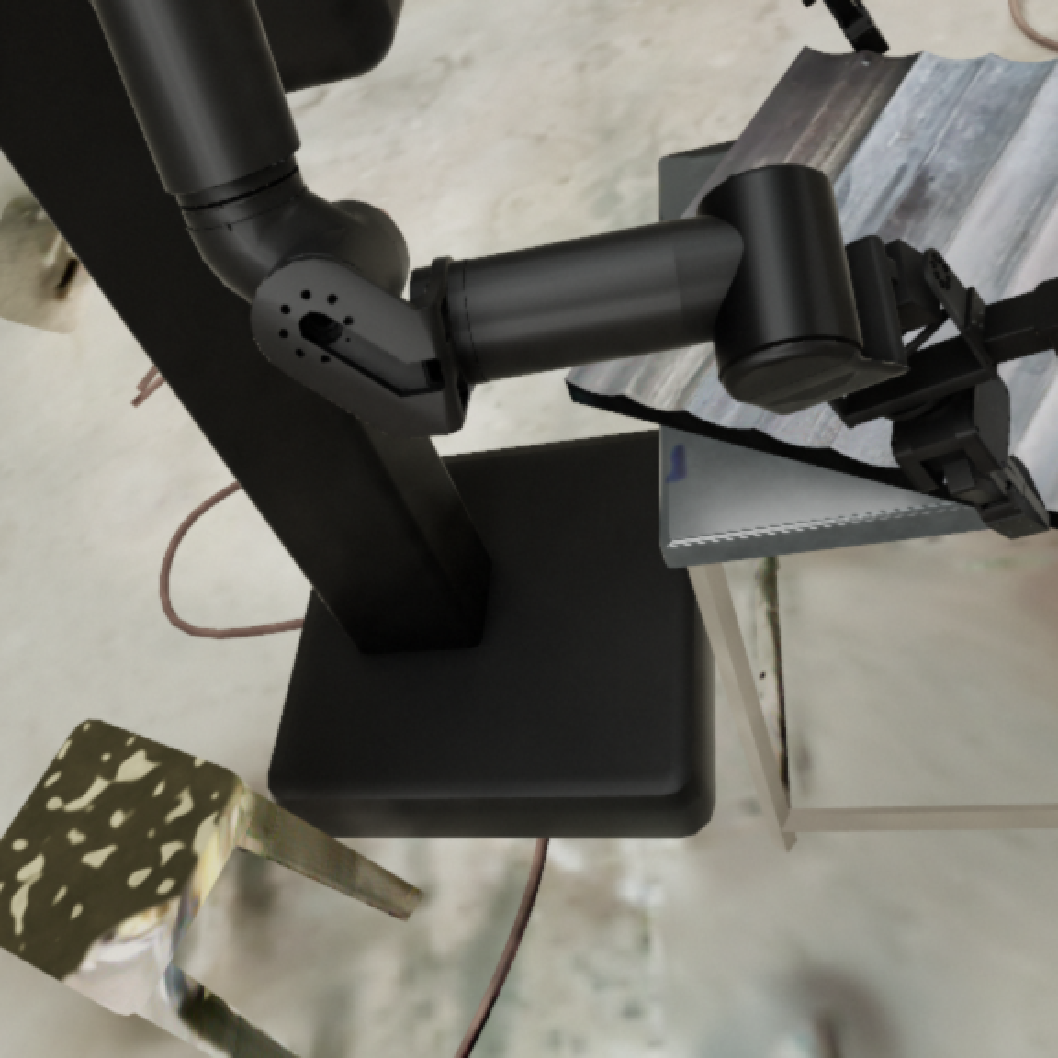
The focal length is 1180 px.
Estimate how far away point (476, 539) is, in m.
1.563
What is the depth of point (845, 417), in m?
0.780
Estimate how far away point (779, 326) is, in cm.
63.3
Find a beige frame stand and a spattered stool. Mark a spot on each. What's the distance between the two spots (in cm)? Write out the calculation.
Beige frame stand: pixel (759, 728), depth ≈ 124.5 cm
Spattered stool: pixel (81, 858), depth ≈ 131.8 cm
Difference in the image plane ≈ 74.9 cm
Depth difference = 131.8 - 124.5 = 7.3 cm
Total distance = sqrt(difference in the image plane^2 + depth difference^2) = sqrt(74.9^2 + 7.3^2) = 75.3 cm
